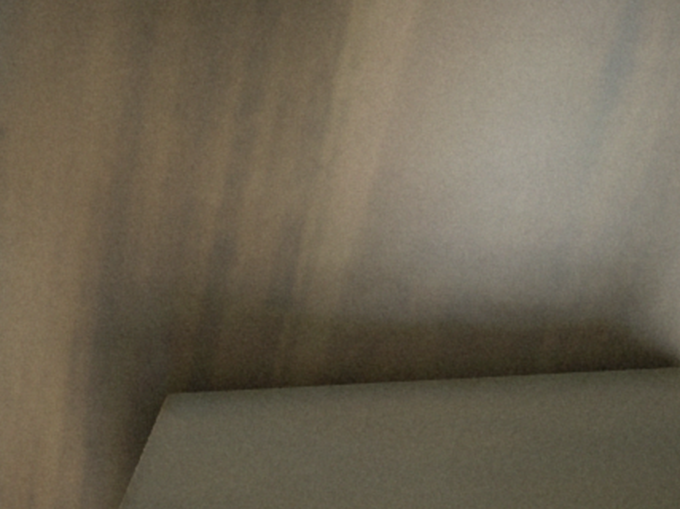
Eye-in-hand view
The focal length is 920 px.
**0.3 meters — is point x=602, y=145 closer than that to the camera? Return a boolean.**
True

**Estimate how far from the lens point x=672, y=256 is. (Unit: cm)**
18 centimeters

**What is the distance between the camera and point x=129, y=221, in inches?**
7 inches

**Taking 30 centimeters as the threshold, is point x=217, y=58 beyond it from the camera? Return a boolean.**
False

